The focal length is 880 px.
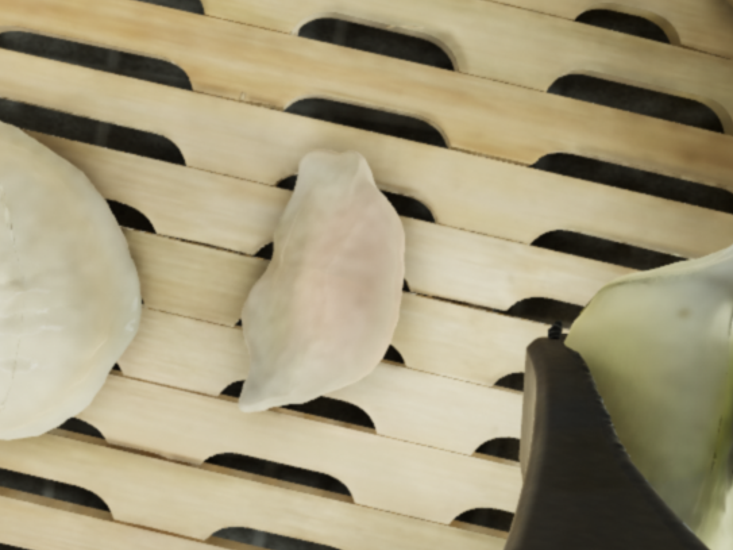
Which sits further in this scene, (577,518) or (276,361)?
(276,361)

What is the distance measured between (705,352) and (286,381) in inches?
2.75

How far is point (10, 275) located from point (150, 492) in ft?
0.173

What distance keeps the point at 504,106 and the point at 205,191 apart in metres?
0.058

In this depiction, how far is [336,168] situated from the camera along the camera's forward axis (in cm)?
15.4

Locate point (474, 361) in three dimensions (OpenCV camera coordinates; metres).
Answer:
(0.020, 0.016, 0.166)

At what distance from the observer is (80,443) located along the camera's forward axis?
0.165 metres

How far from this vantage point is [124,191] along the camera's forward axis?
0.535ft

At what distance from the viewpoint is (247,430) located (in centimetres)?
16.6

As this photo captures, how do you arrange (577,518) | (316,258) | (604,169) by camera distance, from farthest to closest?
(604,169) > (316,258) > (577,518)

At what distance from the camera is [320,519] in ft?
0.549

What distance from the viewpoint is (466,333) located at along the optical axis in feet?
0.545

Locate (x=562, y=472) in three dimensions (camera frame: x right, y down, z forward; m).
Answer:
(0.018, 0.019, 0.084)

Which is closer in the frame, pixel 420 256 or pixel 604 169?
pixel 420 256

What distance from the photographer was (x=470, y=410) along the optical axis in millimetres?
167

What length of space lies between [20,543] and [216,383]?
0.049m

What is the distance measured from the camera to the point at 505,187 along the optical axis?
16.5 cm
